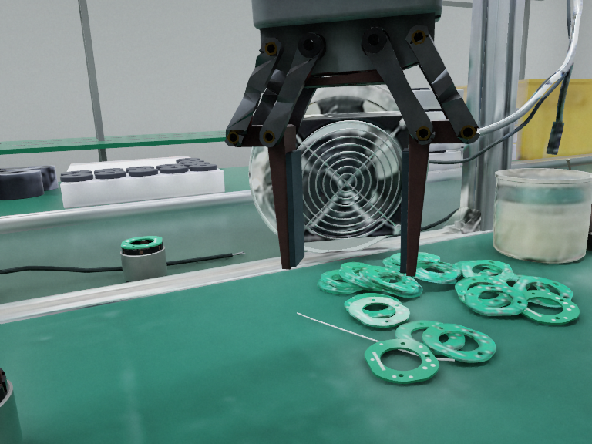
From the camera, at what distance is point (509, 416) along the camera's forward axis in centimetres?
22.5

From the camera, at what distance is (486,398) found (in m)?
0.24

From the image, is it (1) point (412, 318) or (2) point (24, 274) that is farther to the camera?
(2) point (24, 274)

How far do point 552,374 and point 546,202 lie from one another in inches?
8.48

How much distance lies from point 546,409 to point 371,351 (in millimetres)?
96

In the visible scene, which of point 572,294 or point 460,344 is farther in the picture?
point 572,294

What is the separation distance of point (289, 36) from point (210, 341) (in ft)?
0.66

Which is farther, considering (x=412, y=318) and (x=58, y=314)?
(x=58, y=314)

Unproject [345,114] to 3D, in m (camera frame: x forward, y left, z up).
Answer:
(0.431, -0.047, 0.101)

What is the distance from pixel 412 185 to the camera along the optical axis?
211 mm

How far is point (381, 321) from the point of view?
322mm

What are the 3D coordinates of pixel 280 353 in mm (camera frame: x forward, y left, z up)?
(292, 10, -84)

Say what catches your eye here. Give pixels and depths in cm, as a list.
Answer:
- whitish round container (534,203): 43.1 cm
- green ring circuit board (370,354): 27.9 cm

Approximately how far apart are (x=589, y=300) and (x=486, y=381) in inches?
6.26

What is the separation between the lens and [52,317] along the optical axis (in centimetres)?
35.6

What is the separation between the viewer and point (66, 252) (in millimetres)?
602

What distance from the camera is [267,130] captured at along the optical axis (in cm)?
21.8

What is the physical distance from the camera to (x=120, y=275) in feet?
1.66
